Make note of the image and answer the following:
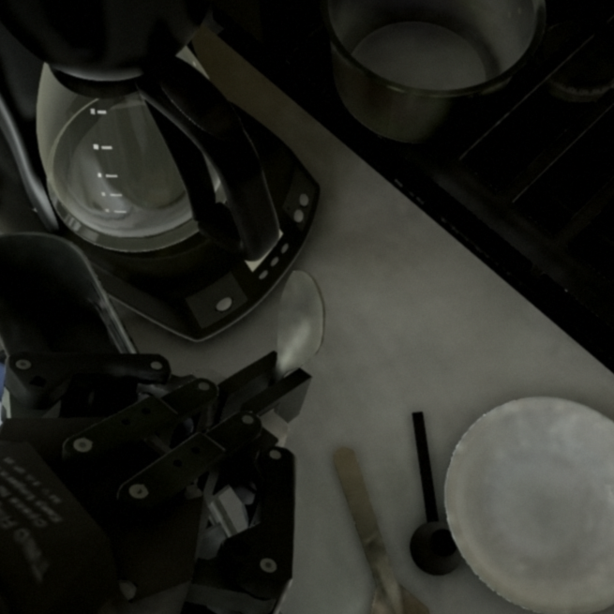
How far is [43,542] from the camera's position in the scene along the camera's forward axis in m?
0.220

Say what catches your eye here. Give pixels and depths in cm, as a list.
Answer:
- white bowl [517, 510]: 56.3 cm
- spoon [292, 347]: 33.3 cm
- black coffee scoop [429, 552]: 53.2 cm
- glass coffee carafe [125, 142]: 50.4 cm

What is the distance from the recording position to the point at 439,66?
66.0cm

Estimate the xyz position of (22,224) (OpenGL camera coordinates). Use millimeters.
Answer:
(-195, 56, -580)

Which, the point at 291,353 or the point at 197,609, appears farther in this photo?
the point at 197,609

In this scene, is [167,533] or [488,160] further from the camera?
[488,160]

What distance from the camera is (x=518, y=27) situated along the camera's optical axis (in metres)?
0.617

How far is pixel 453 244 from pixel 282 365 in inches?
13.34

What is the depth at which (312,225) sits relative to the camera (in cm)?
64.8

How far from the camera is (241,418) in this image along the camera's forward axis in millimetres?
305

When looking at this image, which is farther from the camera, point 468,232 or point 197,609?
point 468,232

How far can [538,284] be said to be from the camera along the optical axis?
63.6cm

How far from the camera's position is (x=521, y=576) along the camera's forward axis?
0.540 metres

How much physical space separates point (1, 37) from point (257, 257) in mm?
210

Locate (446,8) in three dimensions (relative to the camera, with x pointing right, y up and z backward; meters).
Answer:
(0.109, 0.234, -0.671)

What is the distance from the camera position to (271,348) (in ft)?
1.997

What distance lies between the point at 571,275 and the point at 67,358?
1.314ft

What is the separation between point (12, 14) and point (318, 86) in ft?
1.029
